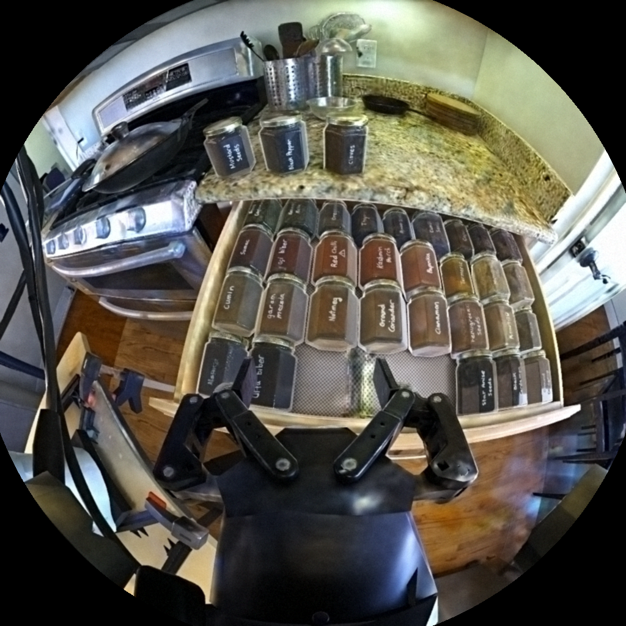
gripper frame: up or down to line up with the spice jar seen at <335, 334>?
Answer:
For pointing at the spice jar seen at <335, 334>, the required vertical shift in the gripper frame is down.
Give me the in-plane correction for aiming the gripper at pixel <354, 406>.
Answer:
The offset is 0.062 m right and 0.162 m down.
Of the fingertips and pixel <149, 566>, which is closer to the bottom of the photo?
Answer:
Pixel <149, 566> is closer to the bottom edge than the fingertips.
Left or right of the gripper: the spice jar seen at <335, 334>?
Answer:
Looks like right.
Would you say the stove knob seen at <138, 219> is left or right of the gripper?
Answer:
Confirmed: left.
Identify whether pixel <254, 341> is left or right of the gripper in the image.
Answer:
Pretty sure it's left.
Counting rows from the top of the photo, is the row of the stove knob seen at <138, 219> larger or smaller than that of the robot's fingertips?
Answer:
The row number is smaller for the stove knob seen at <138, 219>.
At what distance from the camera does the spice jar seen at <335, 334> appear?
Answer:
0.309 m from the camera.
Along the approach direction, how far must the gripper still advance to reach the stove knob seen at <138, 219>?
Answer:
0.223 m from the fingertips.
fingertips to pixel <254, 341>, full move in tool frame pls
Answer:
Measured from the fingertips in the gripper frame, pixel <254, 341> lies 0.085 m left, 0.061 m down and 0.132 m forward.
